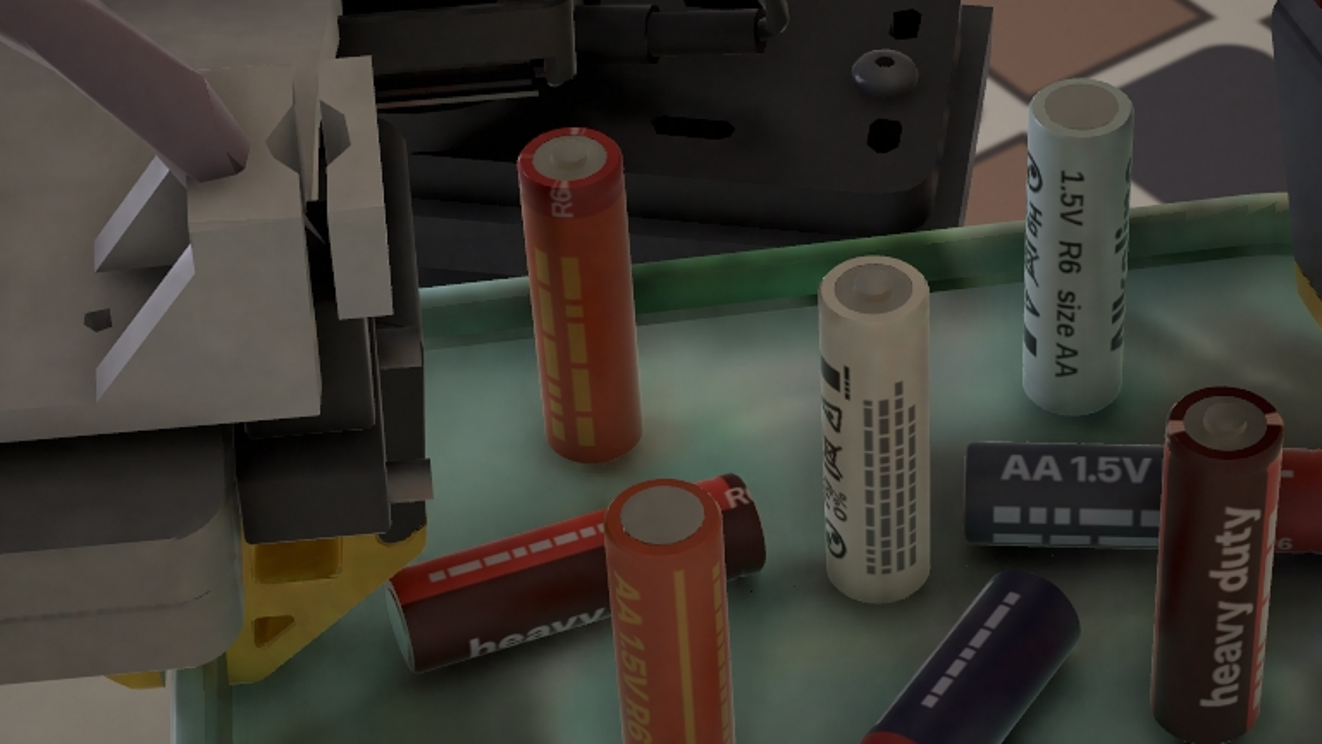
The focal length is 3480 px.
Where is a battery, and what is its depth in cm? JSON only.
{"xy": [453, 601], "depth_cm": 43.7}
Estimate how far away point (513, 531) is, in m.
0.46
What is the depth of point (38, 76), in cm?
35.3
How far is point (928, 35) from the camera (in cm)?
65.4
